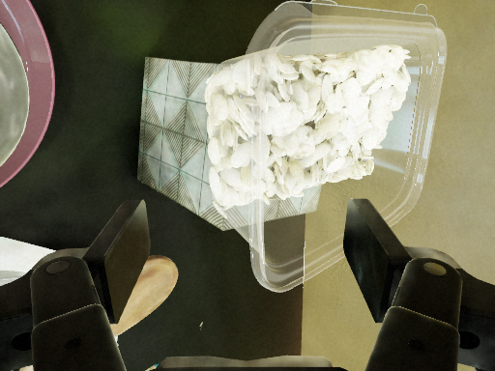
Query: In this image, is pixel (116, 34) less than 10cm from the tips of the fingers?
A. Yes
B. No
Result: B
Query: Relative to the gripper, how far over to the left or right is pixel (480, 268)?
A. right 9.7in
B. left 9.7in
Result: A
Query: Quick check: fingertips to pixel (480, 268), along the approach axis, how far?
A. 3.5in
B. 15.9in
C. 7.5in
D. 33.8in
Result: C
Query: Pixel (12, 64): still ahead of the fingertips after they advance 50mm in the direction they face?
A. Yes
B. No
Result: A
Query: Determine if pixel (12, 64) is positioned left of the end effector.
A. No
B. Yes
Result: B
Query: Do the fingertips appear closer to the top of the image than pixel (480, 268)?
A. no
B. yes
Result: B
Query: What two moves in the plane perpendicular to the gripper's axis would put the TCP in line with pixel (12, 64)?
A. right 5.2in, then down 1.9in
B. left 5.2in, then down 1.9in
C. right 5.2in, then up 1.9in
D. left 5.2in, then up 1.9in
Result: D
